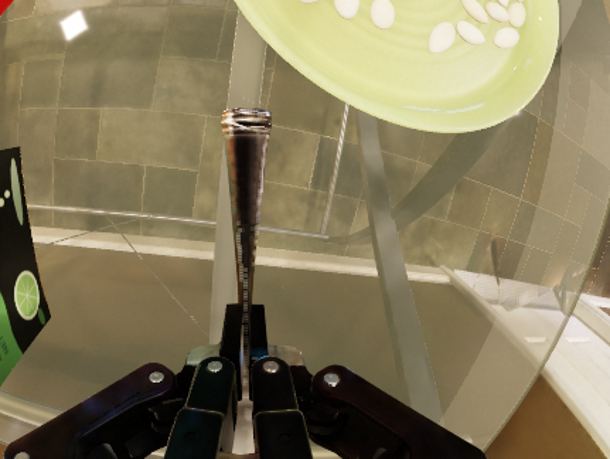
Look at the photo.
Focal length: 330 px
Straight-line distance, the point at [491, 65] to the green plate located at [401, 91]? Answer: Around 0.06 metres.
Straight-line distance, the point at [239, 387] to the point at [364, 2]? Answer: Around 0.17 metres.
Straight-line distance, the point at [399, 408] to the point at [254, 354]? Answer: Around 0.05 metres.
